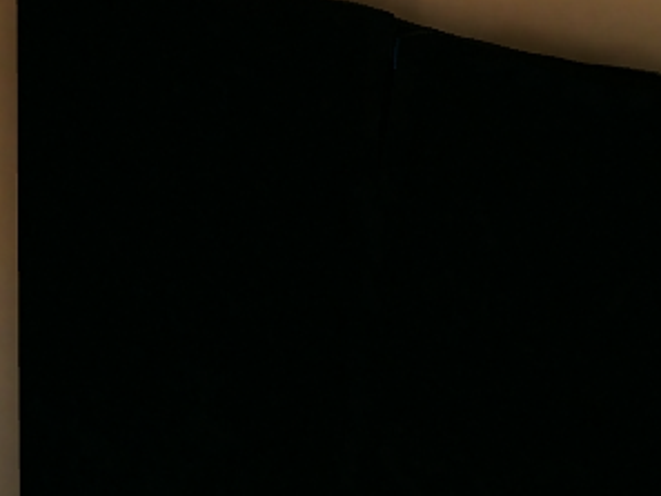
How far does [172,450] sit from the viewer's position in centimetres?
30.0

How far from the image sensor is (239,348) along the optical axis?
28.2 cm

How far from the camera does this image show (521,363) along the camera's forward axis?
0.258 meters

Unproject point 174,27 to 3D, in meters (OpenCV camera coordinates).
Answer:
(-0.027, -0.038, 0.265)

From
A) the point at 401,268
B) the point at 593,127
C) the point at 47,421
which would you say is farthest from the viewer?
the point at 47,421

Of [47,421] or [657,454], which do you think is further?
[47,421]

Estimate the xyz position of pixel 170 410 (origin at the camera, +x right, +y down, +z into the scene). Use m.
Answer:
(-0.031, 0.032, 0.297)

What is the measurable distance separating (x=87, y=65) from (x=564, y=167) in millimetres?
90

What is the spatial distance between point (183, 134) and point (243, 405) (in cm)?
5.3

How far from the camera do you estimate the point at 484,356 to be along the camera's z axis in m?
0.260

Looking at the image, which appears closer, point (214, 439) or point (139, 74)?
point (139, 74)

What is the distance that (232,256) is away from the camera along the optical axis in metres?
0.276

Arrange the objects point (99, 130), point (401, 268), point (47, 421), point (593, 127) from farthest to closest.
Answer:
1. point (47, 421)
2. point (99, 130)
3. point (401, 268)
4. point (593, 127)

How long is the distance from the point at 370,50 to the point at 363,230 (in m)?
0.031

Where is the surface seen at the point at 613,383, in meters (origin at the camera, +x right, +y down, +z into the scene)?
(0.047, 0.023, 0.254)

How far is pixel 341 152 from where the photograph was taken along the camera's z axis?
0.258m

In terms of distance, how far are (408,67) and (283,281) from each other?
1.85 inches

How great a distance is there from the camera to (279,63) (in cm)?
25.7

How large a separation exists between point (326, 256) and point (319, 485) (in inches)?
1.88

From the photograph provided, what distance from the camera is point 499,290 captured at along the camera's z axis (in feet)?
0.835

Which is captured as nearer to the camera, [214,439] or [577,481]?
[577,481]

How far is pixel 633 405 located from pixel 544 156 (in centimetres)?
4.5

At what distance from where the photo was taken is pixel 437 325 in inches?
10.30
